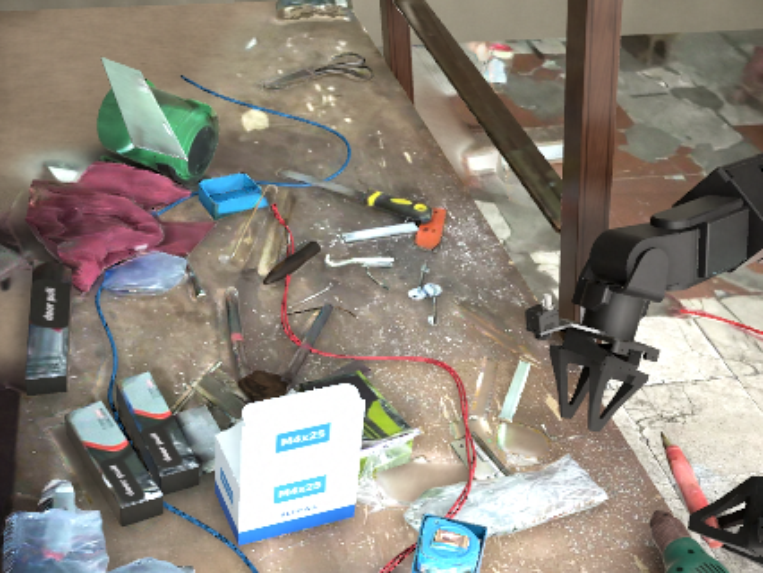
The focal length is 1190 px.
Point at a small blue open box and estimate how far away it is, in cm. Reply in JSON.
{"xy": [219, 206], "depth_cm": 169.3}
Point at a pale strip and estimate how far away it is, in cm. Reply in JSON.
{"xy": [507, 409], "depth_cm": 139.3}
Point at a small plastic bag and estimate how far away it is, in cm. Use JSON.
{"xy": [137, 276], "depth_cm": 154.5}
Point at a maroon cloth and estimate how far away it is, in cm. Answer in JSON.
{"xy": [129, 224], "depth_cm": 163.3}
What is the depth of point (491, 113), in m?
1.669
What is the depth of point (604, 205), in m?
1.368
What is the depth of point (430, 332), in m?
1.515
